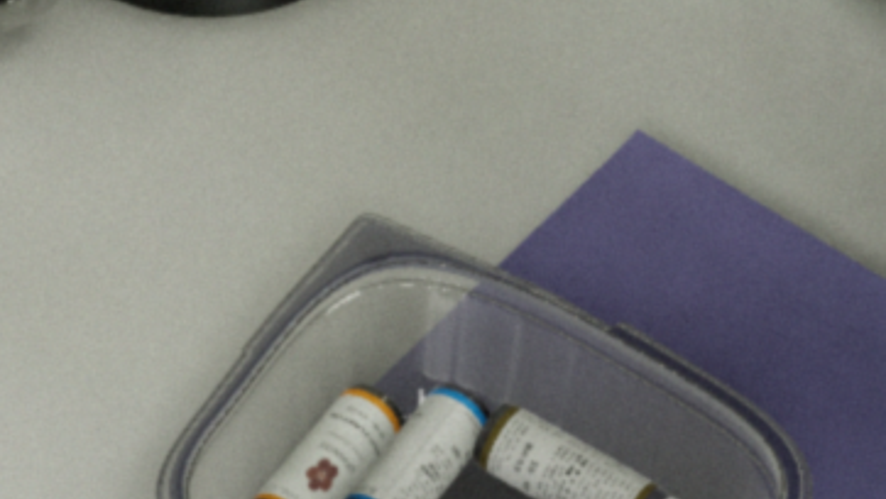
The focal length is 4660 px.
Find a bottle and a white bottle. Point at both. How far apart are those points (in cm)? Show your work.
Bottle: pixel (559, 478), depth ~ 151.7 cm
White bottle: pixel (395, 473), depth ~ 151.5 cm
Gap in the image plane ~ 5.4 cm
Depth gap = 151.7 - 151.5 = 0.2 cm
Total distance = sqrt(gap in the image plane**2 + depth gap**2) = sqrt(5.4**2 + 0.2**2) = 5.4 cm
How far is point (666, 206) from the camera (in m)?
1.621
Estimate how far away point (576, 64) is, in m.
1.667
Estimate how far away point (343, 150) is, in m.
1.642
